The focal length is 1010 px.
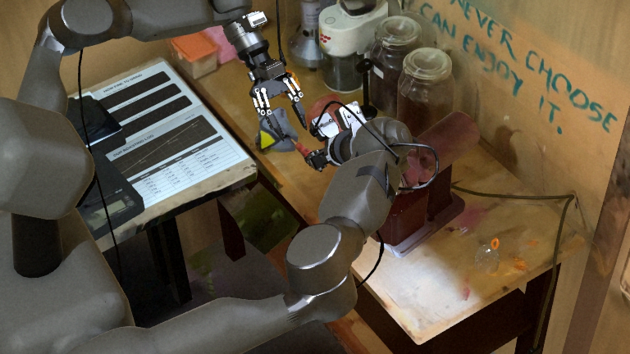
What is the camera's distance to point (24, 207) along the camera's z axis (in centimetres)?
133.4

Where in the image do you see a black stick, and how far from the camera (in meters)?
(363, 68), 2.249 meters

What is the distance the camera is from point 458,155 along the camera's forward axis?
201.3 cm

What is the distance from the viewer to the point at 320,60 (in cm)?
236.6

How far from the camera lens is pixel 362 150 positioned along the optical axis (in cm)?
172.4

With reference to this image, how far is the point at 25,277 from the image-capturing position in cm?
148.7

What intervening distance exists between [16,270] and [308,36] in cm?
112.6

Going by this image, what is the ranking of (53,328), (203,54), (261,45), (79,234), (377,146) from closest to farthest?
(53,328)
(79,234)
(377,146)
(261,45)
(203,54)

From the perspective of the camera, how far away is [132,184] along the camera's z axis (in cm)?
218.1

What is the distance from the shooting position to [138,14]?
1876 millimetres

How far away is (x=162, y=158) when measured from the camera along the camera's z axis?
2234 mm

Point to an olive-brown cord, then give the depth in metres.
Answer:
(532, 350), 2.186 metres

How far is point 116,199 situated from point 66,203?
74.8cm

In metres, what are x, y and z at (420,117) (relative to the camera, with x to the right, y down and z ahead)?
(0.228, -0.129, 2.186)

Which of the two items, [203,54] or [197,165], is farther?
[203,54]

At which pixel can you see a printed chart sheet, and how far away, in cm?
(145,166), 221.8 cm

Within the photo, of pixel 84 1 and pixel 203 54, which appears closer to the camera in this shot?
pixel 84 1

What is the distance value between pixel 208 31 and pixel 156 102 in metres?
0.227

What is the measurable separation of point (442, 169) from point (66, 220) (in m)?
0.775

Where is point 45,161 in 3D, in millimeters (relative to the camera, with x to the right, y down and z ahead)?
(-349, -21, 1311)
